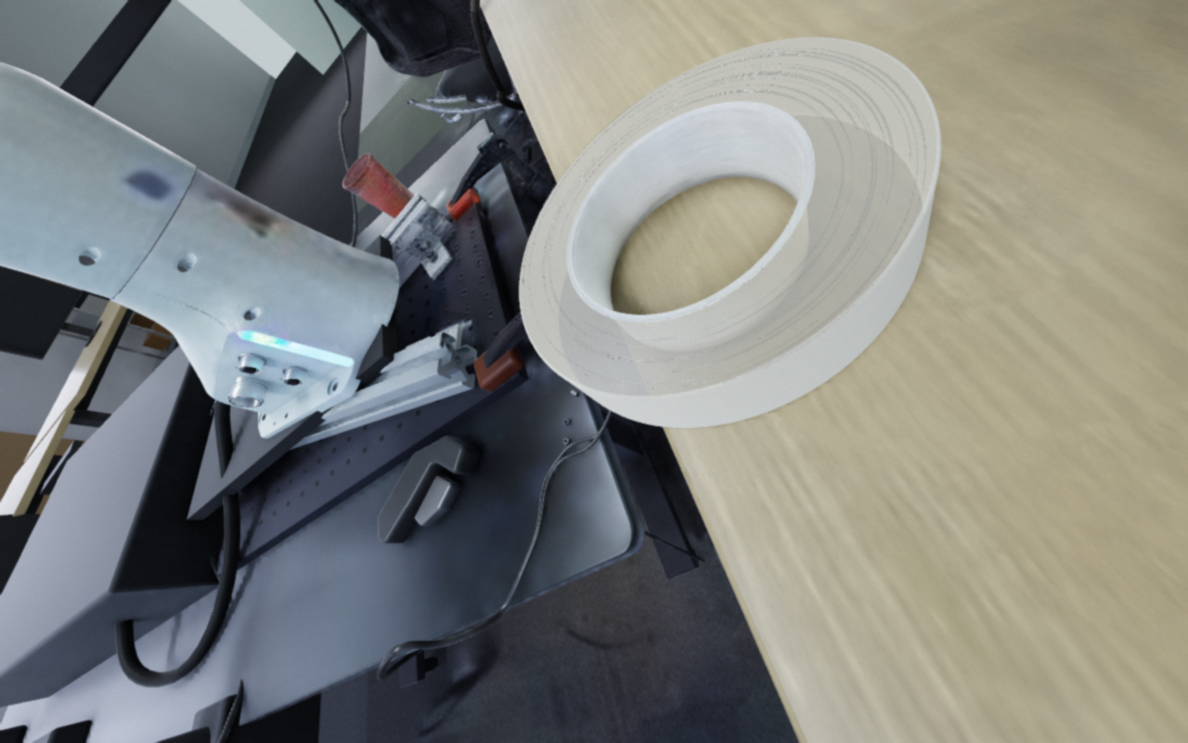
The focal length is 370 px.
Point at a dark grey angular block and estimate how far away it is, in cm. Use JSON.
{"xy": [428, 479], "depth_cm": 30.1}
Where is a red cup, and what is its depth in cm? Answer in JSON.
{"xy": [378, 178], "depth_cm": 44.4}
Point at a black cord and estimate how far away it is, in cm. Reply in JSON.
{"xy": [493, 76], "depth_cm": 41.1}
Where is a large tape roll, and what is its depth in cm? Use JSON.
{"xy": [868, 169], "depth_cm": 9.2}
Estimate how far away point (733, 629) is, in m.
0.78
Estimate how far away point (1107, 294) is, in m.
0.09
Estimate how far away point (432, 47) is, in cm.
81.1
